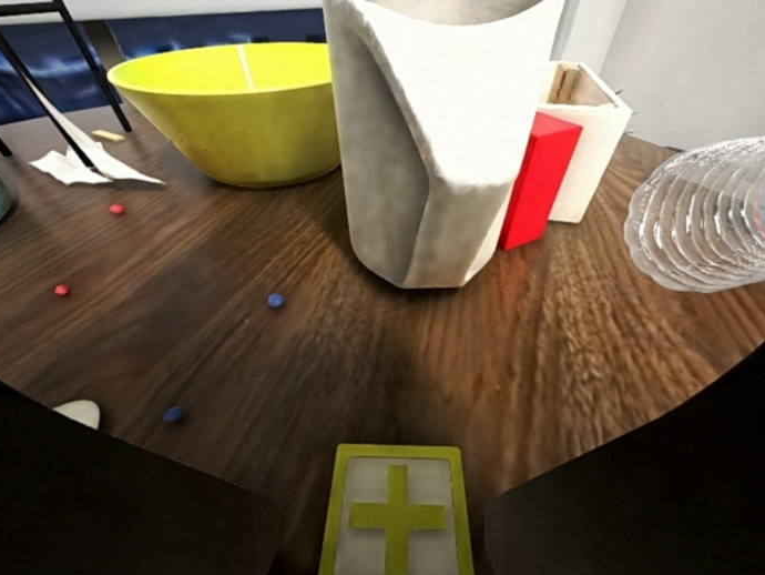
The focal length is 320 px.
Compared with the jaws, the spot at pixel [100, 76] is off to the left.
The forward distance from the fingertips along the tool axis to the white napkin at pixel [70, 173] is 6.9 inches.
To center the black stand at pixel [16, 62] on the tool axis, the gripper moves 9.8 inches left and 8.2 inches up.
Weighing the spot at pixel [389, 426] against the yellow bowl at pixel [281, 125], the one closer to the hand is the spot at pixel [389, 426].
With respect to the gripper tips, the lateral displacement of the white napkin at pixel [70, 173] is 9.6 inches left.
